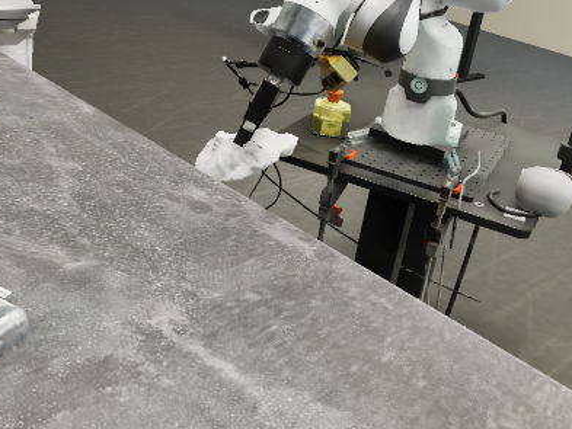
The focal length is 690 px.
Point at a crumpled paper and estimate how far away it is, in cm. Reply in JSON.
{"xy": [258, 157], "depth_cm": 100.4}
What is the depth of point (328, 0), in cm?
102.1
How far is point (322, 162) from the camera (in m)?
1.406
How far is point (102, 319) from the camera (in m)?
0.641
